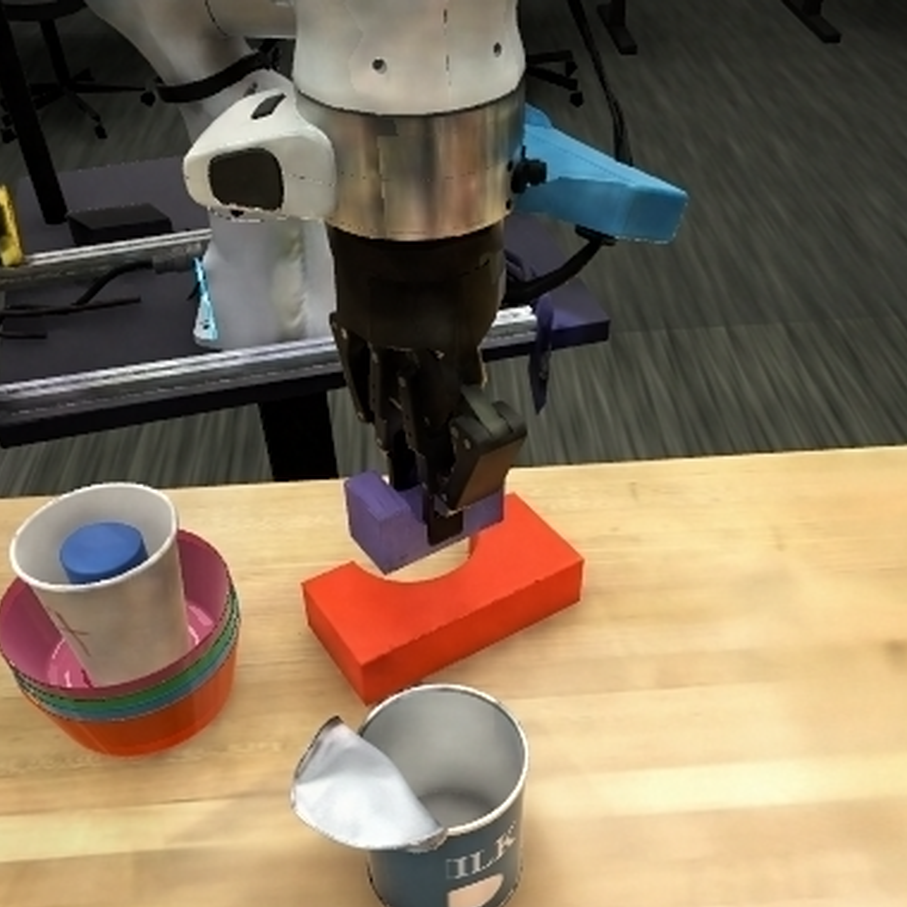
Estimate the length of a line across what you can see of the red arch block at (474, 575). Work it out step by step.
Actual size ≈ 15.5 cm
Endpoints: (325, 649), (558, 534)
Apparent size = √((558 - 325)² + (649 - 534)²) = 260 px
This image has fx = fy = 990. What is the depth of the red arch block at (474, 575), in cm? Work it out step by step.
Distance from the camera = focal length · actual size / apparent size = 990 · 15.5 / 260 = 59.0 cm
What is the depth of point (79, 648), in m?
0.502
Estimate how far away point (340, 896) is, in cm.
47.3
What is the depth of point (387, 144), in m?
0.351
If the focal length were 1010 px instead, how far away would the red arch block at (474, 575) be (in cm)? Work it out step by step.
Distance from the camera = focal length · actual size / apparent size = 1010 · 15.5 / 260 = 60.2 cm
